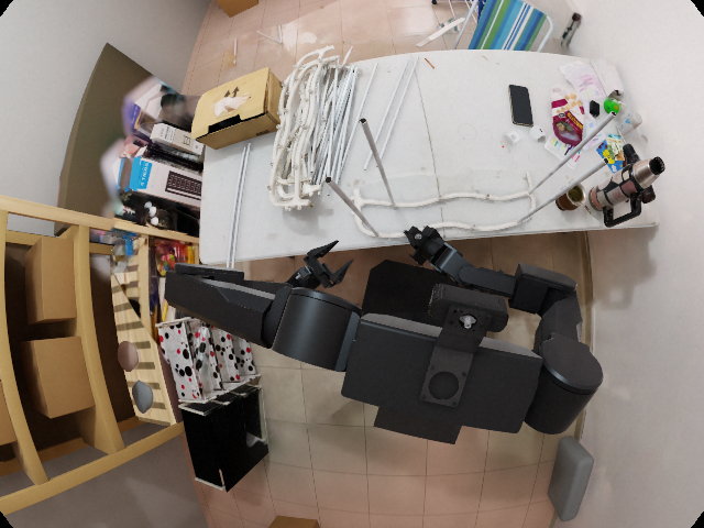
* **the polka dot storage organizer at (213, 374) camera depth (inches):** 55.7
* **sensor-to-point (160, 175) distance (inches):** 58.8
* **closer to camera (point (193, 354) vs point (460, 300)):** point (460, 300)
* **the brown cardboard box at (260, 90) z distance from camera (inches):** 35.0
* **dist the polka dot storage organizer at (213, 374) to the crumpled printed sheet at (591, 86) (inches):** 88.3
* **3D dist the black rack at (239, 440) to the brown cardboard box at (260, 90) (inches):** 68.5
